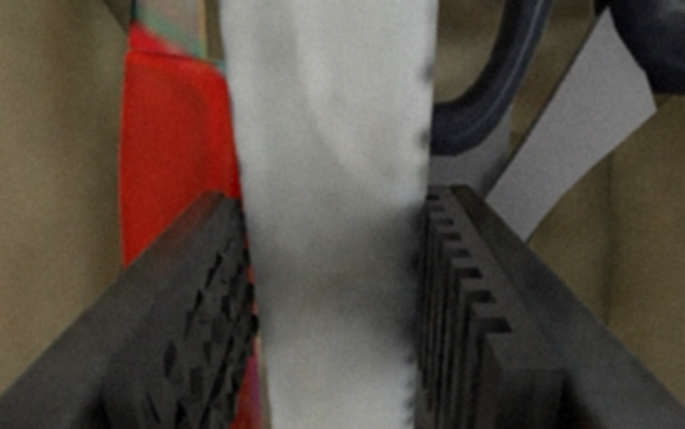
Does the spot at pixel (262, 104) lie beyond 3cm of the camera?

Yes.

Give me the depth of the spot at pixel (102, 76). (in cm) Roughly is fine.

Approximately 14cm.

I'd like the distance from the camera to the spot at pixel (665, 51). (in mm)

Roughly 83mm.

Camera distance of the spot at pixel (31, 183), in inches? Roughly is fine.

The depth is 4in.

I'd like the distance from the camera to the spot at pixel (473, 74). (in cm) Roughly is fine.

Approximately 14cm.

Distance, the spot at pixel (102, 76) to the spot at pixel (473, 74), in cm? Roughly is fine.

~10cm

